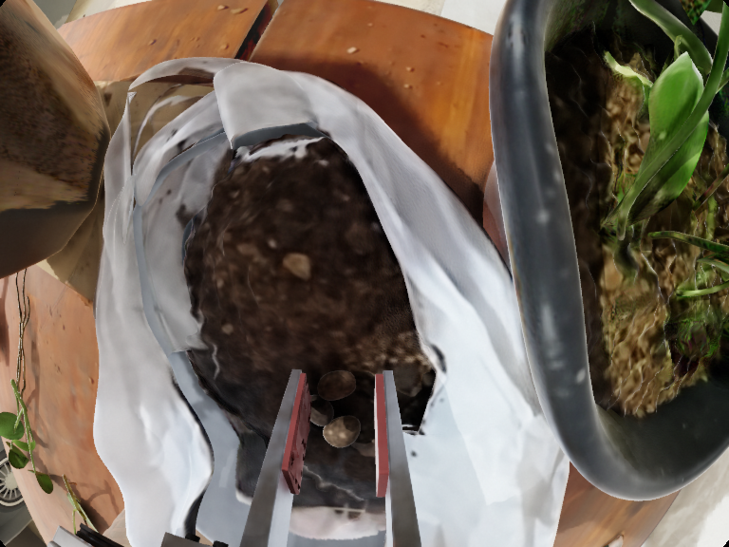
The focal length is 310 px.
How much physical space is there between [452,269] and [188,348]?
0.396ft

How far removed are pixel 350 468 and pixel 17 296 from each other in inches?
11.67

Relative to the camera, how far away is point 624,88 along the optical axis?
72 millimetres

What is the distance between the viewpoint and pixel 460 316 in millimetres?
107

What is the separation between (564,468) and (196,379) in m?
0.181

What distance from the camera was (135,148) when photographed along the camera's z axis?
5.53 inches

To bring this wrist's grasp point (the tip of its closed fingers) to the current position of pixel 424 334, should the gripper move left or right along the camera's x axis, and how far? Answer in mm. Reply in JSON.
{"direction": "right", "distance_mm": 34}

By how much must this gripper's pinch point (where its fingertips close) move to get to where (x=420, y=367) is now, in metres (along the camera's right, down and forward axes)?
(0.034, -0.005, 0.016)

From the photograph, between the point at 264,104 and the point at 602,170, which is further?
the point at 264,104

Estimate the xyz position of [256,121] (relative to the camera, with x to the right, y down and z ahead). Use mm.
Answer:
(-39, -55, 99)

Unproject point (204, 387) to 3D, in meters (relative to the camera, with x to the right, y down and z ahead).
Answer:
(-0.079, 0.056, 0.132)

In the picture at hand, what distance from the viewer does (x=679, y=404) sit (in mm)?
79

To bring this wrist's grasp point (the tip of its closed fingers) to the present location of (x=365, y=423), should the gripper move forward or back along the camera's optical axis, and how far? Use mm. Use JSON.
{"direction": "forward", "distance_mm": 22}

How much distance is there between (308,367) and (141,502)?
0.309 ft

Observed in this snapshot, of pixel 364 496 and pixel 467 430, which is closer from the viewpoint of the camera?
pixel 467 430

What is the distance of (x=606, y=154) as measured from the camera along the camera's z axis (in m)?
0.078

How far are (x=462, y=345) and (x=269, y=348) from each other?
3.03 inches

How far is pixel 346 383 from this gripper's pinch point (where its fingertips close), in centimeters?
0.5

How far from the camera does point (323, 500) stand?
0.471 feet

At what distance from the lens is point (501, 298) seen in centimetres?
9.9

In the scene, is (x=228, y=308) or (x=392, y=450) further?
(x=228, y=308)

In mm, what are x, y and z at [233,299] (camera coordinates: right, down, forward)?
(-51, 10, 114)

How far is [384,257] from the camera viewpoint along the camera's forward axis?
0.119 m

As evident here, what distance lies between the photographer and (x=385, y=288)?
0.121 metres

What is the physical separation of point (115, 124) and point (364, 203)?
17.7cm
